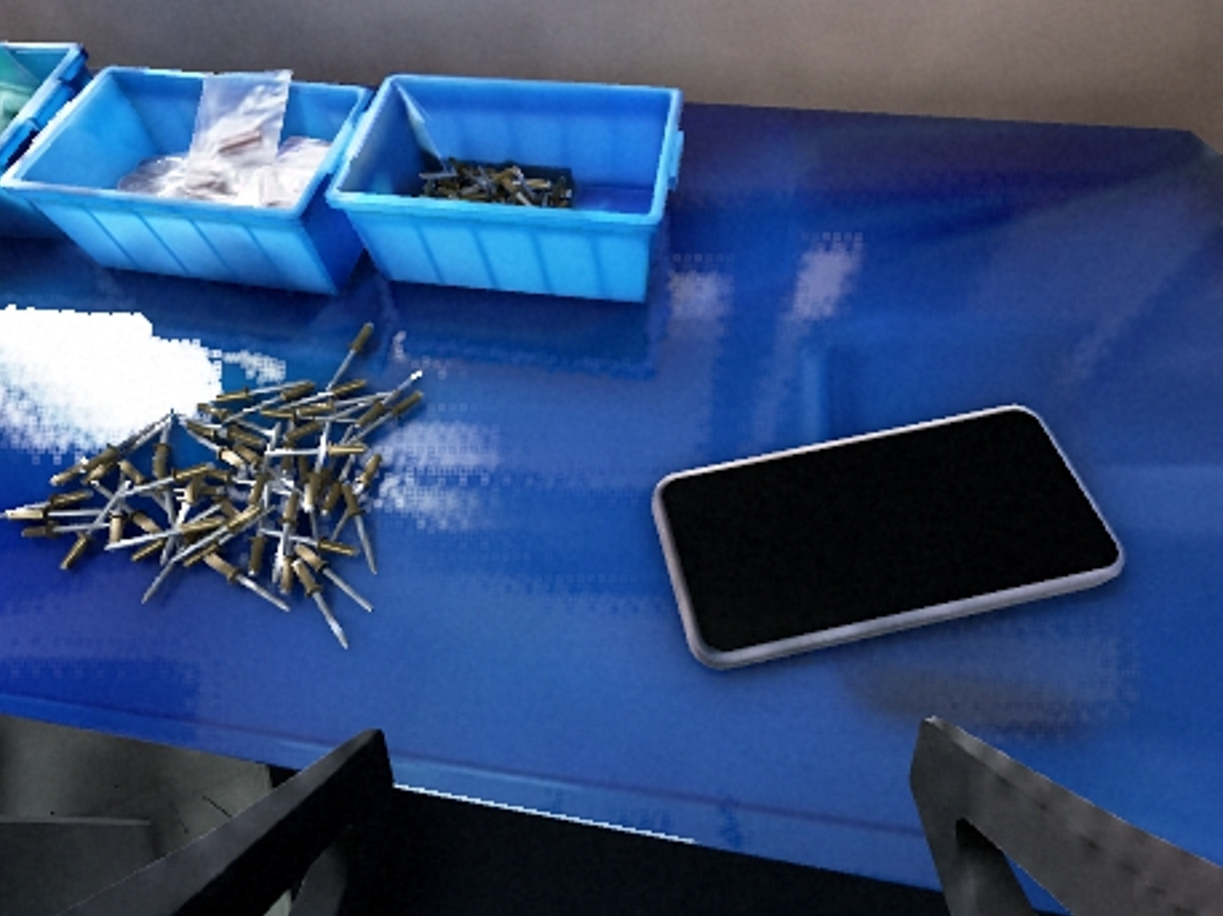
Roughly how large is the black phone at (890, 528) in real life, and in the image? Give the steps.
Physical size ≈ 16.6 cm
Edge pixels: (670, 578), (1084, 486)
Size in the image = √((1084 − 670)² + (578 − 486)²) = 424 px
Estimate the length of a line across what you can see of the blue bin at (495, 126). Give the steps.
Physical size ≈ 14.9 cm
Edge pixels: (339, 167), (667, 196)
Size in the image = √((667 − 339)² + (196 − 167)²) = 329 px
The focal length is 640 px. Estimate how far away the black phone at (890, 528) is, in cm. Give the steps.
Depth = focal length × physical size / size in the image = 640 × 16.6 / 424 = 25.1 cm
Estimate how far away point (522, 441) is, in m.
0.280
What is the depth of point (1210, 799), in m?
0.209
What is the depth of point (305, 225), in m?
0.284
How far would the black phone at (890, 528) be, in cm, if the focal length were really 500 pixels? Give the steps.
Depth = focal length × physical size / size in the image = 500 × 16.6 / 424 = 19.6 cm
